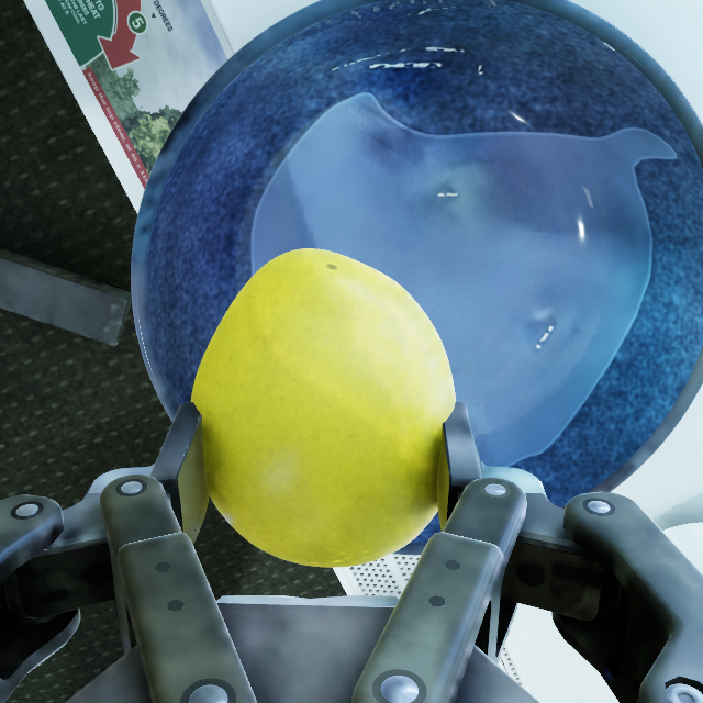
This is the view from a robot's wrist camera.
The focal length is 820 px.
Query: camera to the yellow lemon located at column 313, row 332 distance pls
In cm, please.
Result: Maybe 17.8 centimetres.
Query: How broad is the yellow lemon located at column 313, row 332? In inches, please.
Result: The yellow lemon located at column 313, row 332: about 2.3 inches.
